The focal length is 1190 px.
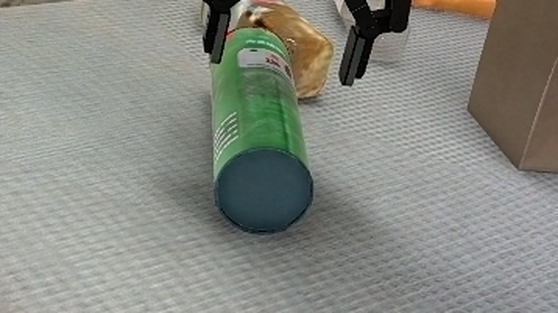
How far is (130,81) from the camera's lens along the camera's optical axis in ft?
3.092

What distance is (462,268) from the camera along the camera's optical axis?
0.806 meters

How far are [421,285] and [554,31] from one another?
0.262 metres

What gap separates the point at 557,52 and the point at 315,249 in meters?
0.268

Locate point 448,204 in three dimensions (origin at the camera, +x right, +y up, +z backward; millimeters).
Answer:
(122, -35, -884)

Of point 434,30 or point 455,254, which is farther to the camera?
point 434,30

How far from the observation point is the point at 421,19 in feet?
4.068

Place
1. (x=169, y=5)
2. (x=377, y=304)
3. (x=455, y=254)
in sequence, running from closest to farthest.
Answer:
(x=377, y=304) → (x=455, y=254) → (x=169, y=5)

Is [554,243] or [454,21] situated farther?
[454,21]

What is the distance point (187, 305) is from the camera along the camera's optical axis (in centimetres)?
69.2

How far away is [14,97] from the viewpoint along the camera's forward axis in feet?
2.863

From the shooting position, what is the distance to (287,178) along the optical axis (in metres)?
0.767

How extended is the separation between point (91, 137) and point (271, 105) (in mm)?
136

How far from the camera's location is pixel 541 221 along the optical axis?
35.20 inches

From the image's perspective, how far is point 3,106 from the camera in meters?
0.856

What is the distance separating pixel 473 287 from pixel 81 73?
1.147 feet

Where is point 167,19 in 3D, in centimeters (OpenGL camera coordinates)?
(-10.2, 12.5, -108.2)
